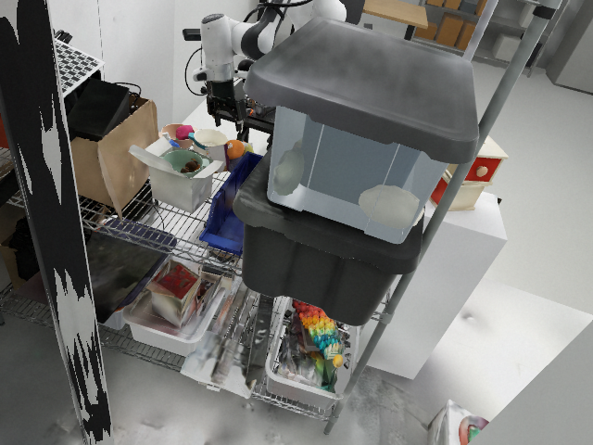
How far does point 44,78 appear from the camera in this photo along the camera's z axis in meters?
0.302

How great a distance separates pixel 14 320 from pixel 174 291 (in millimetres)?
805

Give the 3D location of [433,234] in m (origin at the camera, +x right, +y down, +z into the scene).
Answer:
(0.311, 0.026, 1.002)

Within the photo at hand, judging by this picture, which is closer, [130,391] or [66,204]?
[66,204]

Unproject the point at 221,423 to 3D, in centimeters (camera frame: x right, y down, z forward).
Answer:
(-27.3, 73.5, 161.0)

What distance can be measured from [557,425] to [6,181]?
1.114m

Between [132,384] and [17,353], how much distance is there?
1.488 ft

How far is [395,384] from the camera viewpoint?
1.873 metres

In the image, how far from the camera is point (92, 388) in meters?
0.571

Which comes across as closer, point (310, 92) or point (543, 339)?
point (310, 92)

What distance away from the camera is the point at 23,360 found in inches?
64.85

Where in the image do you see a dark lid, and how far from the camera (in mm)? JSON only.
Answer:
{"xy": [345, 69], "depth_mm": 893}

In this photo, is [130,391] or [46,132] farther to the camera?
[130,391]

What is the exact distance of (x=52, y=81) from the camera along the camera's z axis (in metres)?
0.302

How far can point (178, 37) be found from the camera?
8.862ft

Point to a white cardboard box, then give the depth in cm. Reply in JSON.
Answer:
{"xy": [164, 187], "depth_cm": 131.9}

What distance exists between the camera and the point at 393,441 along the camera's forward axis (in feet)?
5.514

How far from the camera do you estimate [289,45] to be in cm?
93.3

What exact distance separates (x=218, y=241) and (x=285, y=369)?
62.9cm
